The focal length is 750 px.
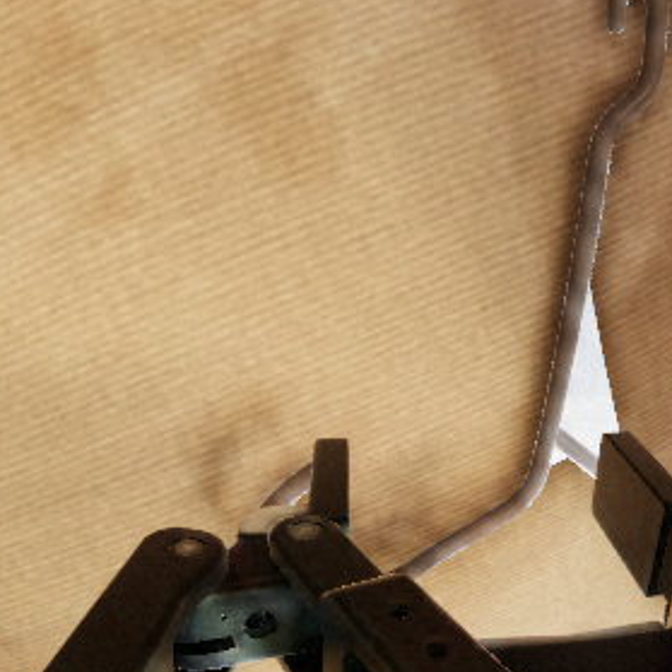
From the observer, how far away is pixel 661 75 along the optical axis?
0.18 meters

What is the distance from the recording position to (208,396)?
0.21m

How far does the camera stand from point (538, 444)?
22.9cm

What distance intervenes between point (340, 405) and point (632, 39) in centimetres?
13.5

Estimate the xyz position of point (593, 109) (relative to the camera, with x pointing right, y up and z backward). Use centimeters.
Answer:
(7.2, 6.2, -19.2)

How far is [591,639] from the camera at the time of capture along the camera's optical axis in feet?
0.30

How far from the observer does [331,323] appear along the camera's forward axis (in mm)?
207

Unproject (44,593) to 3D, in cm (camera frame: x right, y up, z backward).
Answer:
(-9.8, -8.9, -23.0)

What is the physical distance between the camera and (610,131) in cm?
18.8

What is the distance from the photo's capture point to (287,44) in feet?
0.57

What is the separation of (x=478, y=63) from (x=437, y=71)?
0.01 meters

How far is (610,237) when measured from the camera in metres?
0.21

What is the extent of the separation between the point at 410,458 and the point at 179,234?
100mm
